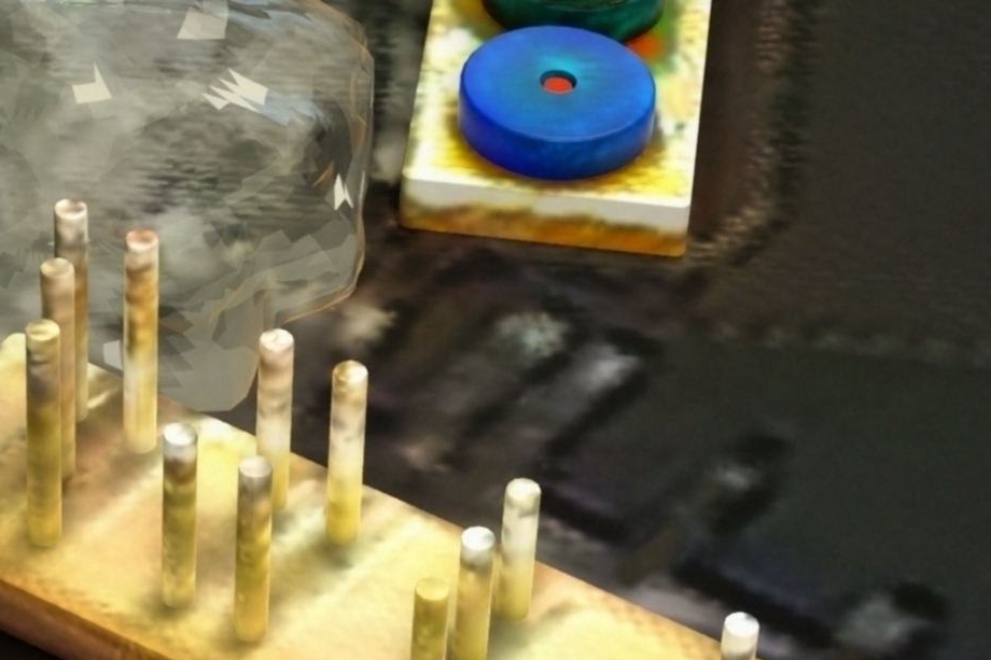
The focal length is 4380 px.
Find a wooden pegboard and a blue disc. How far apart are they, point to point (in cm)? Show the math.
Wooden pegboard: pixel (205, 513), depth ~ 72.8 cm
Blue disc: pixel (573, 118), depth ~ 79.7 cm
Difference in the image plane ~ 9.6 cm
Depth difference = 79.7 - 72.8 = 6.9 cm
Distance = sqrt(difference in the image plane**2 + depth difference**2) = sqrt(9.6**2 + 6.9**2) = 11.8 cm
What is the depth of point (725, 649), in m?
0.690
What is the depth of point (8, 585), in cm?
71.3
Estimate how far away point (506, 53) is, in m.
0.811
